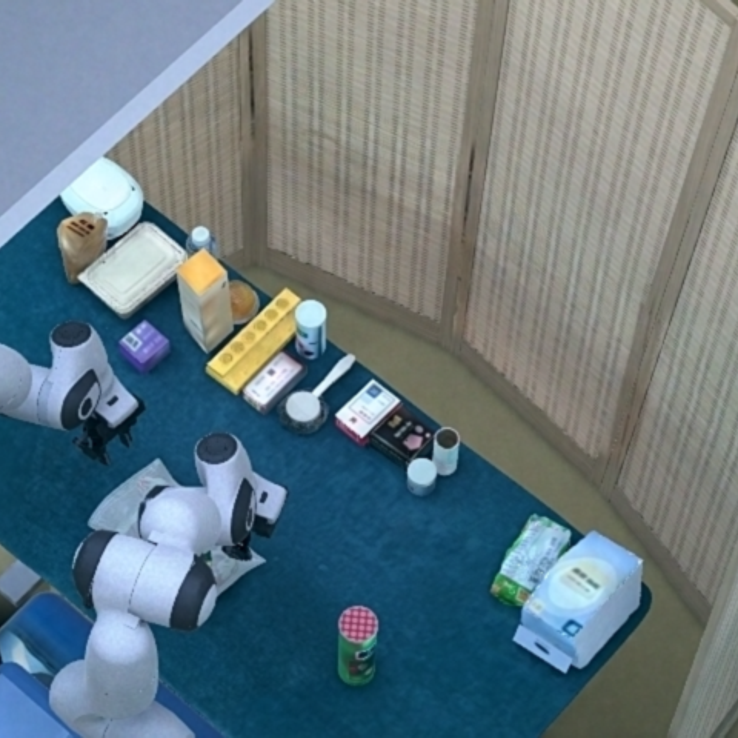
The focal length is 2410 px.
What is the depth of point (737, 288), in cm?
414.6
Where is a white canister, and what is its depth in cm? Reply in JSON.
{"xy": [312, 348], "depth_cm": 447.6}
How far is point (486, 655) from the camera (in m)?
4.214
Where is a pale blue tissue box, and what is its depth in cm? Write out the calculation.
Position in the image: (608, 588)
Opposite edges: (538, 654), (626, 550)
Apparent span = √((626 − 538)² + (654 − 550)²) = 136 px
Actual span ≈ 23.7 cm
Distance = focal length × actual span ÷ apparent span = 2410 × 23.7 ÷ 136 = 420.0 cm
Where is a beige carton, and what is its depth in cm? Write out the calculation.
Position in the image: (203, 308)
Opposite edges: (181, 304), (230, 296)
Apparent span = √((230 − 181)² + (304 − 296)²) = 50 px
Actual span ≈ 9.3 cm
Distance = focal length × actual span ÷ apparent span = 2410 × 9.3 ÷ 50 = 448.3 cm
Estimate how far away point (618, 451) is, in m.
4.979
